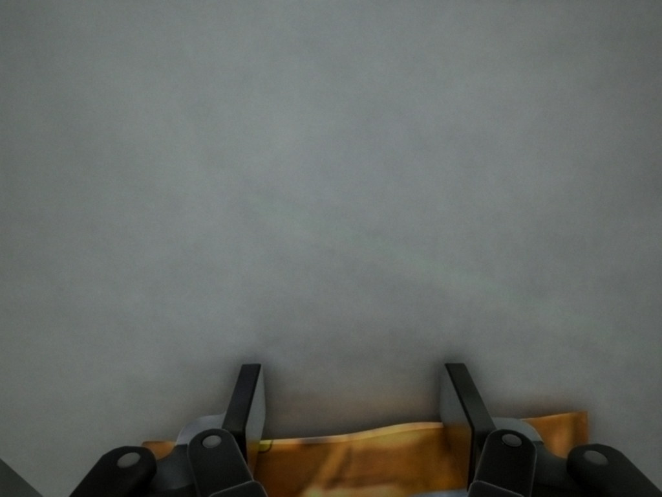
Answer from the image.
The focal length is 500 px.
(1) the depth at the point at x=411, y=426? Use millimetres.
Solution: 167 millimetres.
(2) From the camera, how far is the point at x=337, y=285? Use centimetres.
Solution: 16.5 centimetres.
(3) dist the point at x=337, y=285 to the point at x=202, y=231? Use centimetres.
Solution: 4.8 centimetres.
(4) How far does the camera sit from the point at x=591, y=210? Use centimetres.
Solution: 15.7 centimetres.
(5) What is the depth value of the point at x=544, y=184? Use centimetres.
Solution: 15.5 centimetres.
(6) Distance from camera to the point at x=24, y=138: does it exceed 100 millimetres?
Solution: Yes.
